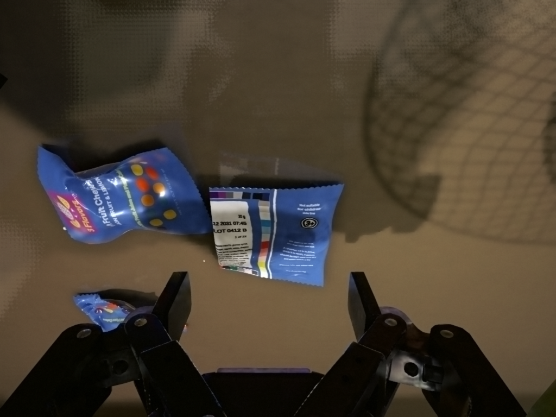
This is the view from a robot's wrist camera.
The blue packet @ (294, 226) sits 20.3 cm from the camera.
The surface at (130, 5) sits deeper in the scene than the surface at (234, 374), by 2.6 cm.
The 3D distance between the blue packet @ (294, 226) and the surface at (349, 242) comes to 4.4 cm.
From the viewpoint of this photo, the surface at (451, 249) is 22.8 cm away.
Of the surface at (101, 266) and the surface at (270, 97), the more distant from the viewpoint is the surface at (101, 266).
